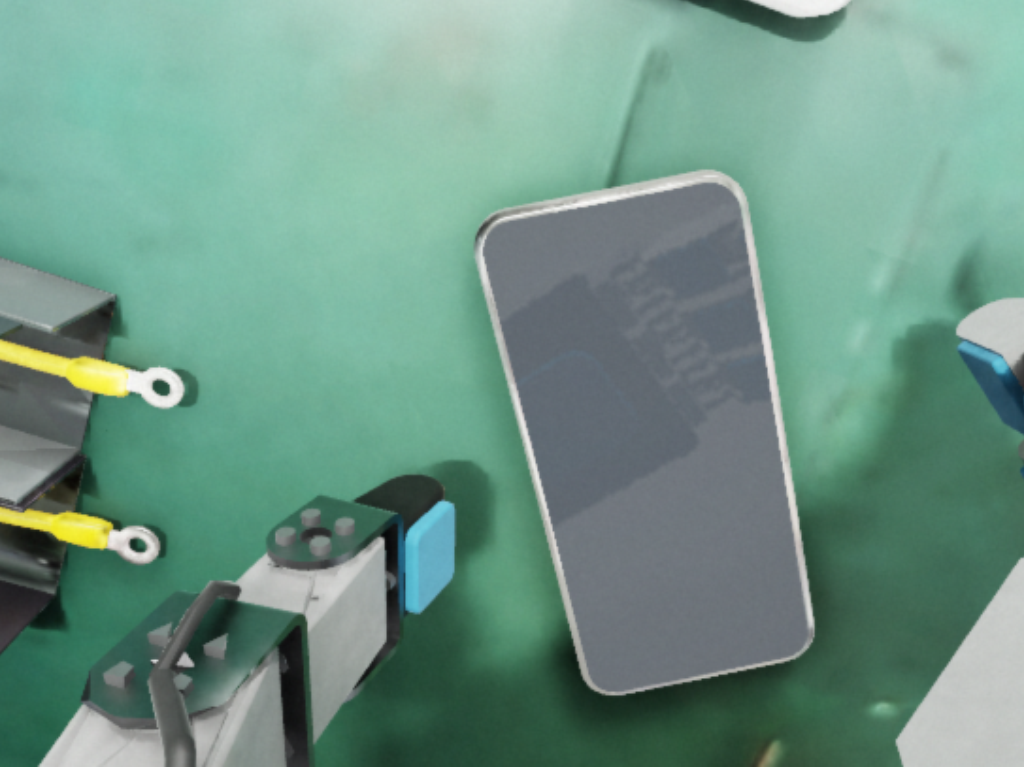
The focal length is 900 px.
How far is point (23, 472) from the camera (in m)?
0.241
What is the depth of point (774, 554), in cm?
27.3
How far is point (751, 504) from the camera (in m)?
0.267
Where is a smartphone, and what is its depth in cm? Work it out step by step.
Position in the image: (642, 294)
Edge pixels: (526, 458), (780, 409)
Span in the image = √((780 − 526)² + (458 − 409)²) = 259 px
Actual span ≈ 7.4 cm
Depth = focal length × actual span / span in the image = 900 × 7.4 / 259 = 25.7 cm
